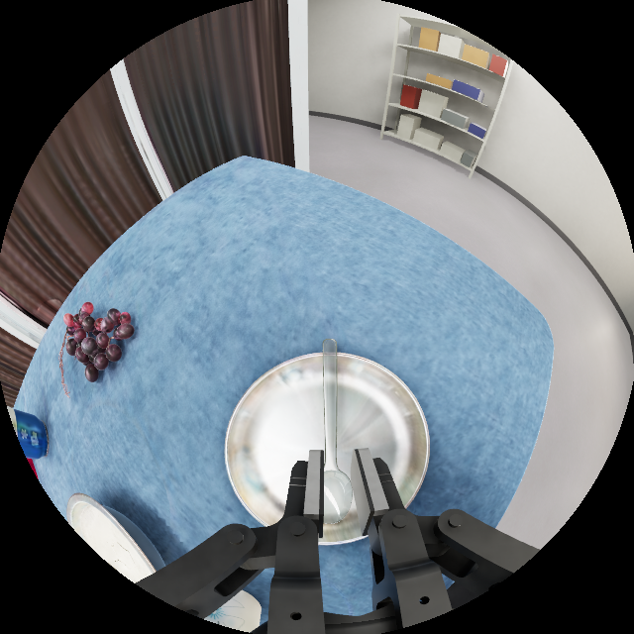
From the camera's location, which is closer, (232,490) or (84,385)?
(232,490)

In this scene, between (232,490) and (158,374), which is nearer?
(232,490)

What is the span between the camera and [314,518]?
0.174 feet

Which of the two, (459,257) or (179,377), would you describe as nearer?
(179,377)

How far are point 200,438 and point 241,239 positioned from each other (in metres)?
0.20

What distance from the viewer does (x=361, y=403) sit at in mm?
150

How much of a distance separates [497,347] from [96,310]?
0.46 meters

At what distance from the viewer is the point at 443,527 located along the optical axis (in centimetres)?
3.9

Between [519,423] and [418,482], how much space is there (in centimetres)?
12.7

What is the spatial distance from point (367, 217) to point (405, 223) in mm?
49

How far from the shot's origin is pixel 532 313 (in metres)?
0.18

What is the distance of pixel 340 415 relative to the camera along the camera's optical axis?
14.6 centimetres

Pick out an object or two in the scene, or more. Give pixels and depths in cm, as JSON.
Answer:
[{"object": "dark red grapes", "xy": [92, 348], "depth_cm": 13.5}, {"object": "metal spoon", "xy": [341, 499], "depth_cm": 11.5}]

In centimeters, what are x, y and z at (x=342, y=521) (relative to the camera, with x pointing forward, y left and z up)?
(10.7, -1.7, -14.2)

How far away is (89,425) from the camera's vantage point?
12.4 cm

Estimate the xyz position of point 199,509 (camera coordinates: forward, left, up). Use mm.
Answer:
(108, 90, -147)

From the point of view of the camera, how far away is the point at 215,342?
0.17 m

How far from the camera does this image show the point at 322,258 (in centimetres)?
21.0
